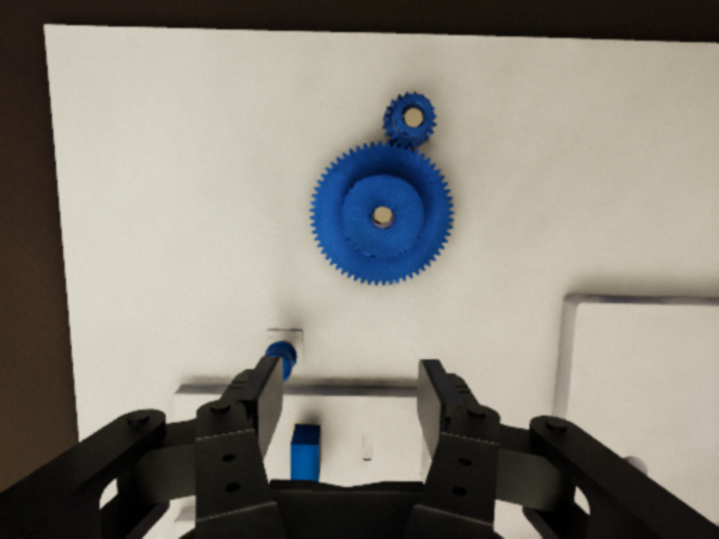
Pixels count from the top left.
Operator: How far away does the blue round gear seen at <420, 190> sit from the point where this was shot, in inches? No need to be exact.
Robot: 7 inches
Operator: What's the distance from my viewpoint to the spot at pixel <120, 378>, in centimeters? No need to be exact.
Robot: 20 centimeters
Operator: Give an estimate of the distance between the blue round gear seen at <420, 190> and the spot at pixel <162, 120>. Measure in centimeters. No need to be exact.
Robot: 12 centimeters
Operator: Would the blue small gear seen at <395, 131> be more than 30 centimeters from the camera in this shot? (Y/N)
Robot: N
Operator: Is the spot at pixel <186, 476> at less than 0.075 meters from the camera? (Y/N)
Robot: N
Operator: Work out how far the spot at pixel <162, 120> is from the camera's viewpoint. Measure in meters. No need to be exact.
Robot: 0.18 meters
